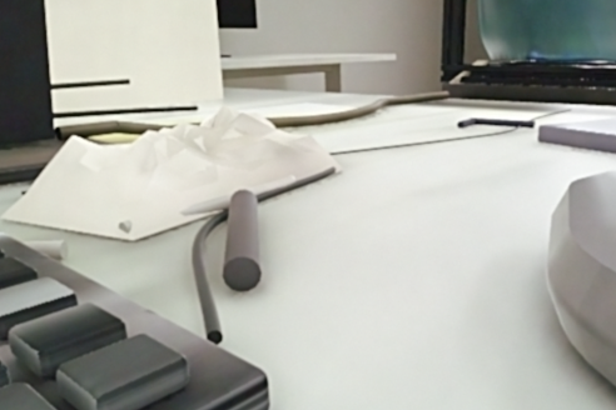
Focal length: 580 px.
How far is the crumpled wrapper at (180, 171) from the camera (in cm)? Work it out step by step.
Real span ≈ 12.9 cm
Edge pixels: (11, 207), (318, 143)
Span in the image = √((318 − 11)² + (207 − 143)²) = 314 px
Distance from the camera = focal length × real span ÷ span in the image = 580 × 12.9 ÷ 314 = 23.8 cm
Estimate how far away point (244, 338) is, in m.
0.128
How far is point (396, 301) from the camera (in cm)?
14.5
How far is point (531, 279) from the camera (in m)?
0.158
